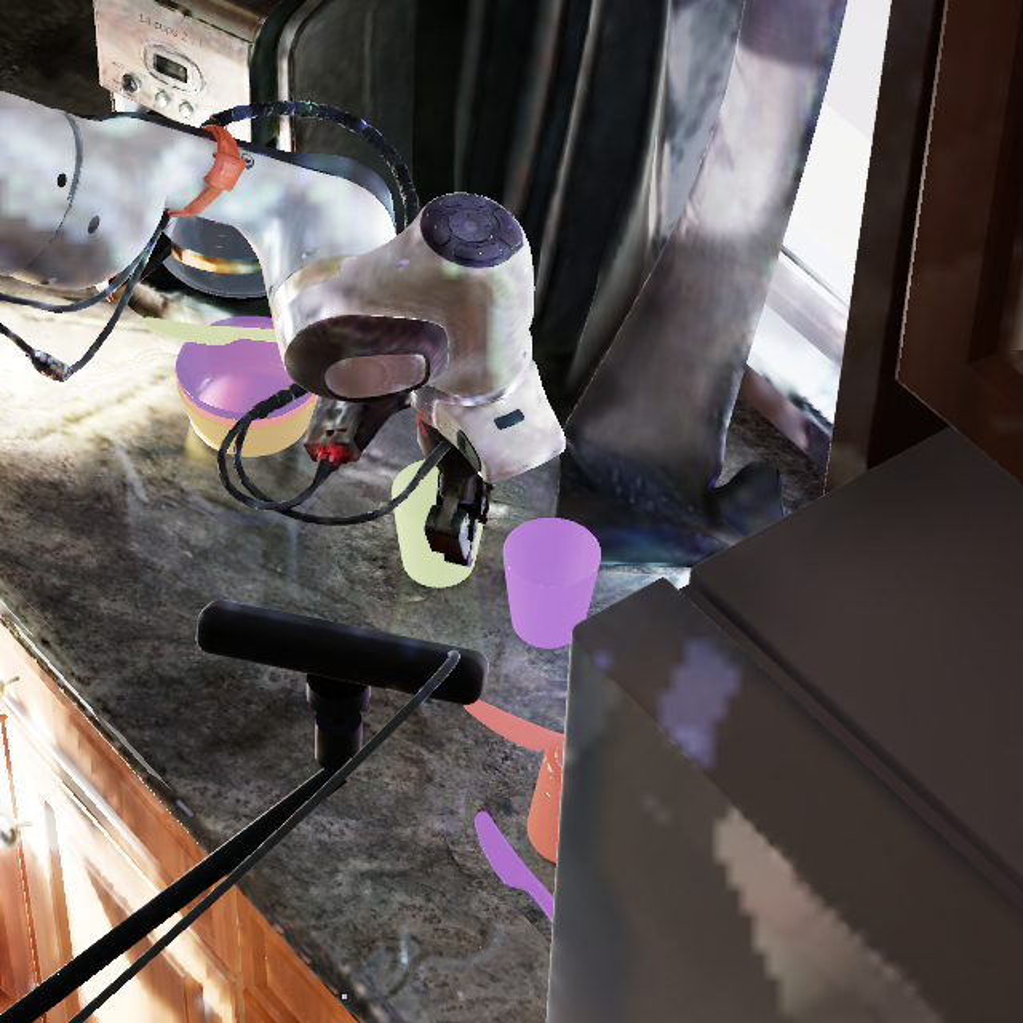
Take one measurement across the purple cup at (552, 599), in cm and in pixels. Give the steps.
True size ≈ 10.3 cm
Opposite edges: (552, 517), (552, 648)
Apparent size = 648 - 517 = 131 px
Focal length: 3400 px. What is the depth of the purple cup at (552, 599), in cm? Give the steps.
Distance = focal length * true size / apparent size = 3400 * 10.3 / 131 = 267.3 cm
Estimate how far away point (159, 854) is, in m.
2.71
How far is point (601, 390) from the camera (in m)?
2.77
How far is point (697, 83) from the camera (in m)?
2.62
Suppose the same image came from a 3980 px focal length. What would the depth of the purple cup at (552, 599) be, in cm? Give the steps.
Distance = focal length * true size / apparent size = 3980 * 10.3 / 131 = 312.9 cm
